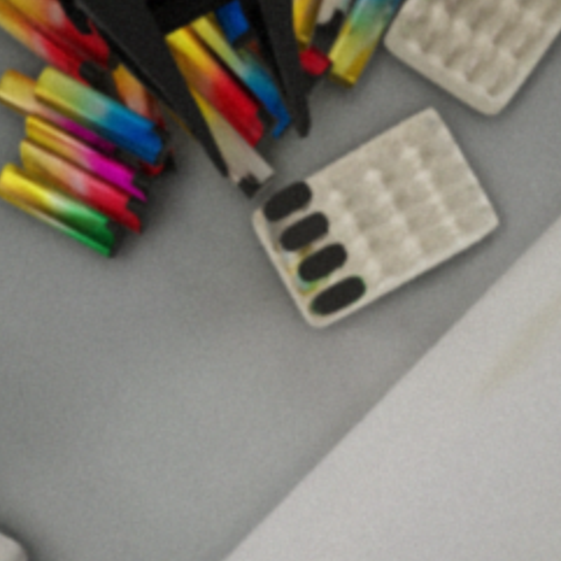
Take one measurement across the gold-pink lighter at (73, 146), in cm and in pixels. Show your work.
True size ≈ 8.2 cm
Opposite edges: (26, 119), (155, 193)
Apparent size = √((155 - 26)² + (193 - 119)²) = 149 px
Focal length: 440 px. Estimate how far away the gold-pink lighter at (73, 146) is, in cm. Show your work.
Depth = focal length · true size / apparent size = 440 · 8.2 / 149 = 24.2 cm
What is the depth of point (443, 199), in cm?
24.4
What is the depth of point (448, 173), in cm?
24.3
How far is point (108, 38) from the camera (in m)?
0.18
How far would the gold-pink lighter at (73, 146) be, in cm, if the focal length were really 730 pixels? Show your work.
Depth = focal length · true size / apparent size = 730 · 8.2 / 149 = 40.2 cm
